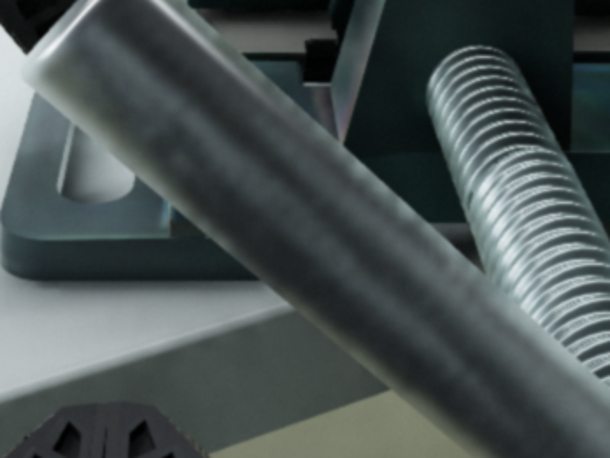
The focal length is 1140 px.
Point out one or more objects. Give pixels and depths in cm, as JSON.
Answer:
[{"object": "bench vise", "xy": [558, 128], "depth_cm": 16.7}]

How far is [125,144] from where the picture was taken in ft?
0.24

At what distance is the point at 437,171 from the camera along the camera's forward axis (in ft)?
0.55

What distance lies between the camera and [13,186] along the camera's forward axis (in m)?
0.18

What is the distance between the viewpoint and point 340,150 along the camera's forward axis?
7.9 cm

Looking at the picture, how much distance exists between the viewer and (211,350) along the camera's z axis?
0.555 ft

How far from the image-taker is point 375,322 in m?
0.08

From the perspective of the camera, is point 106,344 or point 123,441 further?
point 106,344

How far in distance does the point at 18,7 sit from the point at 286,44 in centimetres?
4.9

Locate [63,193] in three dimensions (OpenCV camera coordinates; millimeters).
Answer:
(-43, -6, 199)

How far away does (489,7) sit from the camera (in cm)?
15.7

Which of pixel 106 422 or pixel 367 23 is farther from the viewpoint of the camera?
pixel 367 23

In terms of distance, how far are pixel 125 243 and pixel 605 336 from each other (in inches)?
3.43

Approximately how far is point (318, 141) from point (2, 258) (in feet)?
0.36

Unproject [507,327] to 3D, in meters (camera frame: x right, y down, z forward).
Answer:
(0.014, 0.007, 0.082)

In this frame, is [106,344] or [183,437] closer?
[183,437]

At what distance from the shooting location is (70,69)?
0.07 metres

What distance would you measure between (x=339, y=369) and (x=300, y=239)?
0.11m
